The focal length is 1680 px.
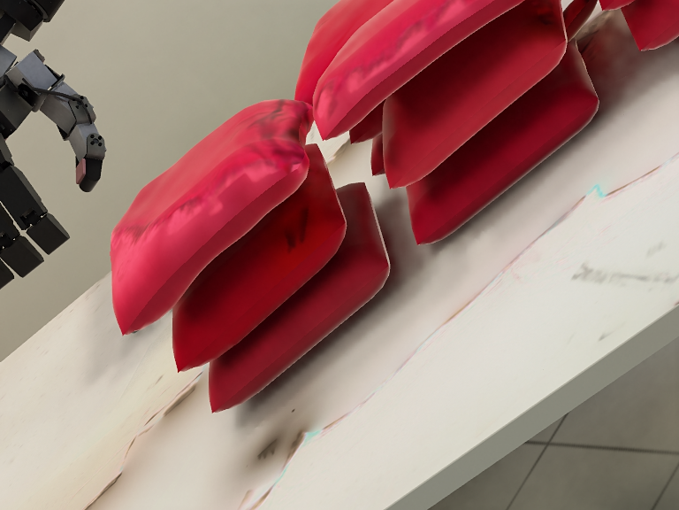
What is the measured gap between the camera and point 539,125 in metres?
1.27

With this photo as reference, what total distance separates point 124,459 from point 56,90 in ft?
1.44

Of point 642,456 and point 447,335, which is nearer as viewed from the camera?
point 447,335

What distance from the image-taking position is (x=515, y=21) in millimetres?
1276

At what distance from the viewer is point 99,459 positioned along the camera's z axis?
1537 millimetres

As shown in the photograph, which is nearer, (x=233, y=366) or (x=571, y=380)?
(x=571, y=380)

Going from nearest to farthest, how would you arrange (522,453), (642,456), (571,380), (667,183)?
1. (571,380)
2. (667,183)
3. (642,456)
4. (522,453)

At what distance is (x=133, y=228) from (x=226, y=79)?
1.53m

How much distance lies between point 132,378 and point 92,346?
174 millimetres

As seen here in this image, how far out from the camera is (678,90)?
1207 mm

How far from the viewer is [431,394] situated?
115.9cm

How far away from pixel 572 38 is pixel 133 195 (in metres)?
1.64

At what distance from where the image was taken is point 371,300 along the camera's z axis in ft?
4.40

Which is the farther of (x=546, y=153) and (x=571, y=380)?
(x=546, y=153)

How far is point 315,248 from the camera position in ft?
4.25

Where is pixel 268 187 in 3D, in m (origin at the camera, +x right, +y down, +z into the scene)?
(-0.053, -0.050, 1.245)

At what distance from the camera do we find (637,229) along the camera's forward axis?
1.11 meters

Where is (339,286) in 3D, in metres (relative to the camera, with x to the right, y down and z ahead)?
(0.000, 0.025, 1.314)

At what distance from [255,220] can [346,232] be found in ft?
0.37

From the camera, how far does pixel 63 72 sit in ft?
9.26

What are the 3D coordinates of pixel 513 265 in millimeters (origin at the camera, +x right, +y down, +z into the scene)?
(124, 7, 1205)

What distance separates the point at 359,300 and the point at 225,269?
10.9 cm

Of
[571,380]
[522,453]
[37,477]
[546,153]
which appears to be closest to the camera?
[571,380]
